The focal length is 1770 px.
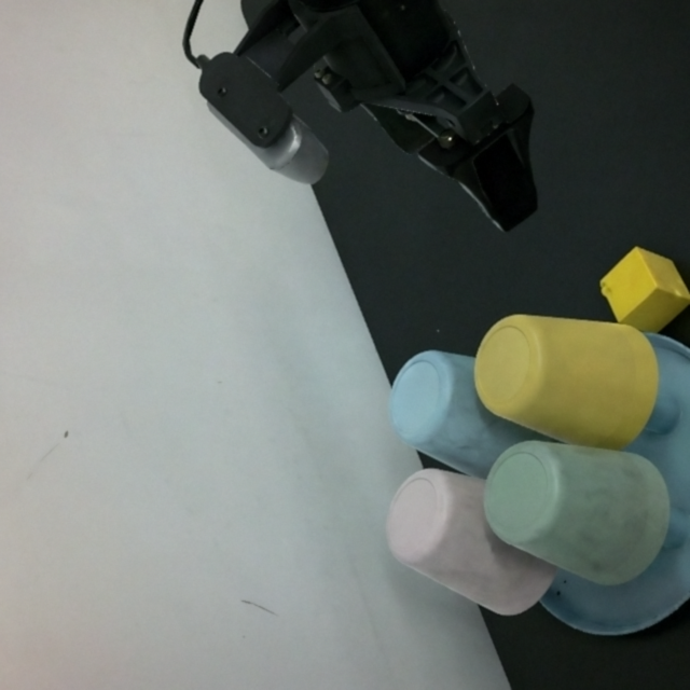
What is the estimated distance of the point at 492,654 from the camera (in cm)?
112.5

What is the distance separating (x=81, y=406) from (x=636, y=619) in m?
0.352

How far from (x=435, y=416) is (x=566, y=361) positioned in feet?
0.293

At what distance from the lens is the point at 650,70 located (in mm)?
1124

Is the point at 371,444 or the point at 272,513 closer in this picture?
the point at 272,513

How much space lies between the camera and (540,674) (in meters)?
1.092

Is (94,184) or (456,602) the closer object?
(456,602)

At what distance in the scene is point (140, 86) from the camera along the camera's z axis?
52.84 inches

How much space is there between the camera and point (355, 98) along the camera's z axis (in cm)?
82.3

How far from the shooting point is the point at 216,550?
1039 millimetres

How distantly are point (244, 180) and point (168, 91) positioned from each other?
0.096 meters

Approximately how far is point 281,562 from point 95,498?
0.127m

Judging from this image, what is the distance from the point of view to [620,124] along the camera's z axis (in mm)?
1135

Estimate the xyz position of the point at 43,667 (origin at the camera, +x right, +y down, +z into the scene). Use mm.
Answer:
(-154, 165, 902)

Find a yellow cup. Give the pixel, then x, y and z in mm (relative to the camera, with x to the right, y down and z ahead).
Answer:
(561, 383), at (117, 21, 953)

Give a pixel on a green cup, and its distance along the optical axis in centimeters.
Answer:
(566, 487), 92.5 centimeters

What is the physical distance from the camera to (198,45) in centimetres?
143.9

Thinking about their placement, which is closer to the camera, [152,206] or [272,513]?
[272,513]

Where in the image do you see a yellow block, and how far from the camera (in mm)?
(652, 281), 1039 mm

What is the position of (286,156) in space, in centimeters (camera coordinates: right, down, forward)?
(-2.6, -8.2, 76.8)
